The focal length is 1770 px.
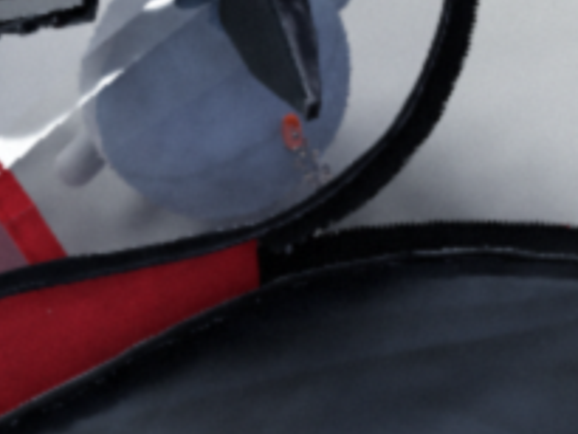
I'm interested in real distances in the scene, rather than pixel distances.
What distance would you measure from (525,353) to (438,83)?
8.8 cm

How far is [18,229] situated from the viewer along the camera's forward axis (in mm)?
437

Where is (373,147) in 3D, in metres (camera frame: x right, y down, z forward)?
(0.023, -0.019, 0.487)

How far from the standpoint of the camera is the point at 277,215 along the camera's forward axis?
0.47 metres

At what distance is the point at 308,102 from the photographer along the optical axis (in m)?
0.42

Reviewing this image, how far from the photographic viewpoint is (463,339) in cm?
46.6

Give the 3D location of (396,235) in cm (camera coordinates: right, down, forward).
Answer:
(3.0, 0.5, 49.8)

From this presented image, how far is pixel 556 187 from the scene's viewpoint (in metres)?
0.54

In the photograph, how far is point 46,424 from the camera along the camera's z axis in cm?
43.1

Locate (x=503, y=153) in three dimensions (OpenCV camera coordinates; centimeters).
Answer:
(6.6, -2.0, 55.4)

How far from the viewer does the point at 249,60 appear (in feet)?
1.47

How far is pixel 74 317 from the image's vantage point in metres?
0.44

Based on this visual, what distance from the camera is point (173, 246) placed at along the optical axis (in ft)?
1.48
